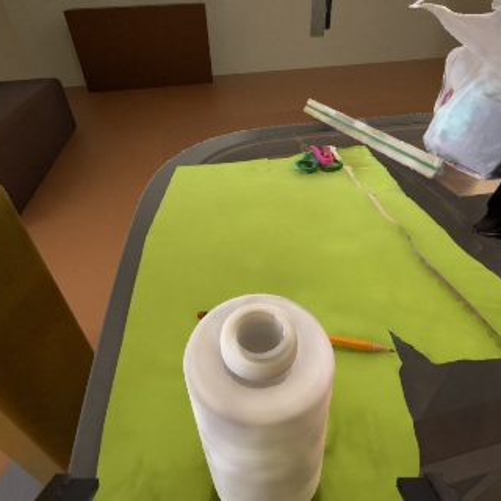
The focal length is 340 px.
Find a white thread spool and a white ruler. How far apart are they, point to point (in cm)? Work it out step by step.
White thread spool: at (281, 401), depth ≈ 9.6 cm
White ruler: at (381, 141), depth ≈ 51.2 cm
Offset in the image plane ≈ 27.9 cm
Depth offset = 51.2 − 9.6 = 41.6 cm
Distance = √(offset in the image plane² + depth offset²) = √(27.9² + 41.6²) = 50.1 cm
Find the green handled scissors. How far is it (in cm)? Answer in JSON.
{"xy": [309, 162], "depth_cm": 46.7}
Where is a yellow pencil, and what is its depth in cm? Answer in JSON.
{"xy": [351, 343], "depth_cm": 23.4}
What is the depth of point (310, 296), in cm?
27.5
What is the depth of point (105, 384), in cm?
22.5
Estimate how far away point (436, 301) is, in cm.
26.6
